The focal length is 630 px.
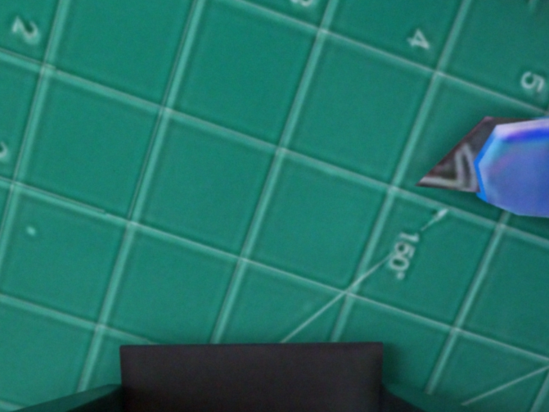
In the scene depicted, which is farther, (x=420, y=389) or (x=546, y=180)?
(x=420, y=389)

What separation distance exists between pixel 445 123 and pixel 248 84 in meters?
0.042

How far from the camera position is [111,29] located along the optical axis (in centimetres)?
12.8

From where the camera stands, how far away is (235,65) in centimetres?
13.0

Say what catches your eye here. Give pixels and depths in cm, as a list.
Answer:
- blue utility knife [537, 156]: 12.3 cm

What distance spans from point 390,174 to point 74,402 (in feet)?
0.257

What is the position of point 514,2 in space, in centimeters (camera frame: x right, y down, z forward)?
(4.8, -4.1, 12.8)

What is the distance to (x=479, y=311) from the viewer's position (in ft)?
0.465

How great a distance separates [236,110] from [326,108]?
1.9 cm

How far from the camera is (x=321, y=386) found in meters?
0.141

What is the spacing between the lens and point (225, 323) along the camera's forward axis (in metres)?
0.142

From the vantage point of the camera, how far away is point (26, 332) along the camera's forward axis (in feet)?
0.463

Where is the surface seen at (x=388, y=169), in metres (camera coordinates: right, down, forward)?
(0.024, -0.008, 0.135)

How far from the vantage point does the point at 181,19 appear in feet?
0.419

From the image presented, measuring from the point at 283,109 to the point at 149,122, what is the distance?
2.8 centimetres

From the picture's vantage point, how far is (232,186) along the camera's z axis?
0.443ft
